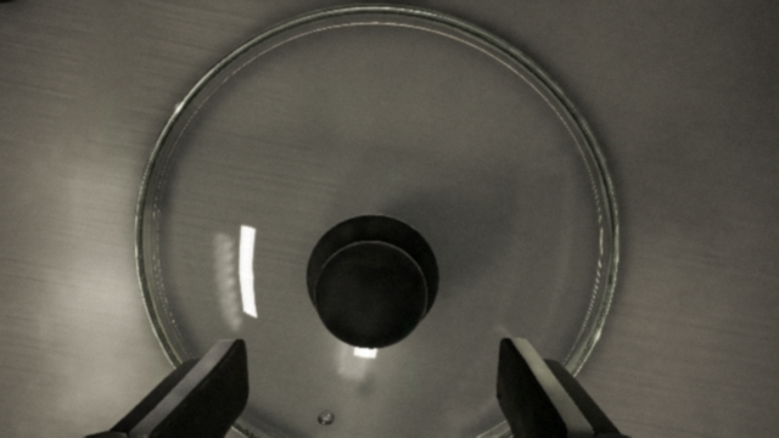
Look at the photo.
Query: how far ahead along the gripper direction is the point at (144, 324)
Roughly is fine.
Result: 3 in.
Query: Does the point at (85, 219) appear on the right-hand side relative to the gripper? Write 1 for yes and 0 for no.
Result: 0
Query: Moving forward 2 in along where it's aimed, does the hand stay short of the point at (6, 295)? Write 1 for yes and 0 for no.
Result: 1
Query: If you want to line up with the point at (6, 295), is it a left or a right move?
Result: Left.
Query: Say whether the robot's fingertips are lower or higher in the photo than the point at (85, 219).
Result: Lower.
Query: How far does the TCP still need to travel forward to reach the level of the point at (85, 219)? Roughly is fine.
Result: 3 in.
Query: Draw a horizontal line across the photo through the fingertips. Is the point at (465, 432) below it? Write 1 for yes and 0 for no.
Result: 1.
